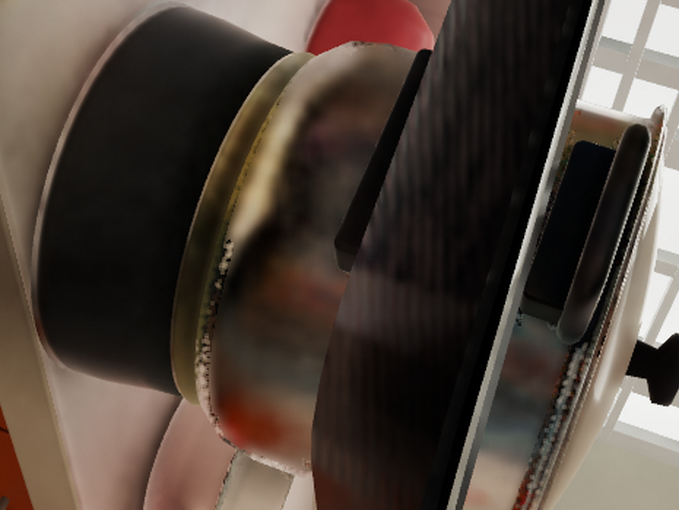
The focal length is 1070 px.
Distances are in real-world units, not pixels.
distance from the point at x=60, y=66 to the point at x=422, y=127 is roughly 481 mm
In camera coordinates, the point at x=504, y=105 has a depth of 121 mm.
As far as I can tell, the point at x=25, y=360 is 665 mm from the camera.
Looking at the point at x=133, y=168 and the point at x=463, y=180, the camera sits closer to the point at x=463, y=180.
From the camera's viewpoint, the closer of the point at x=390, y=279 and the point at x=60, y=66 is the point at x=390, y=279.
